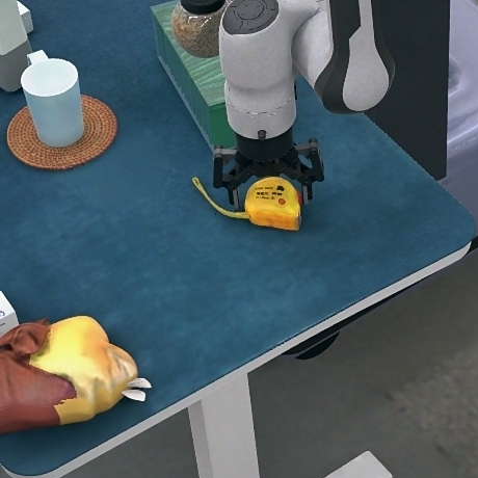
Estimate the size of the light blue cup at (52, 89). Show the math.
True span ≈ 14.0 cm
Opposite edges: (40, 49), (69, 145)
Span in pixels = sqrt((69 - 40)^2 + (145 - 49)^2) = 100 px
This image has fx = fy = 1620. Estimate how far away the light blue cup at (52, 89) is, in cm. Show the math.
Depth = focal length * true span / span in pixels = 1620 * 14.0 / 100 = 226.8 cm
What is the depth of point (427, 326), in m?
3.00
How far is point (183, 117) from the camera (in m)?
2.34
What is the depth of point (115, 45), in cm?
245.8
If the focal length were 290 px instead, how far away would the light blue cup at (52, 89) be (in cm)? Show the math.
Depth = focal length * true span / span in pixels = 290 * 14.0 / 100 = 40.6 cm
